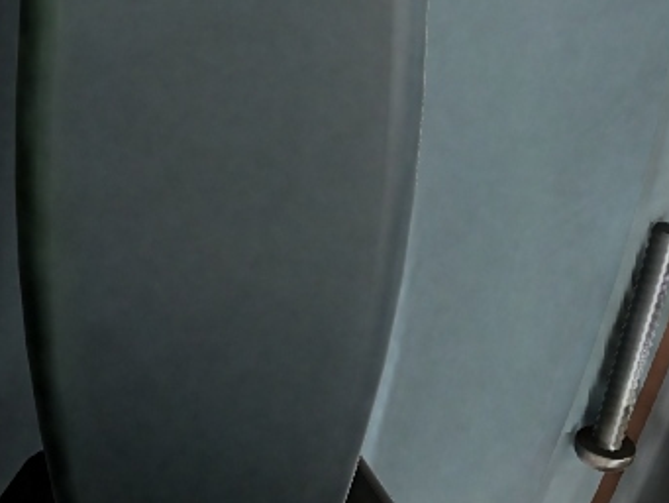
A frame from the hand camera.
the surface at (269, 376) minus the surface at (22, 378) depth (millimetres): -41
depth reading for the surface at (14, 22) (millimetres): 106
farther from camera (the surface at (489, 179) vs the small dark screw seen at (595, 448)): small dark screw seen at (595, 448)
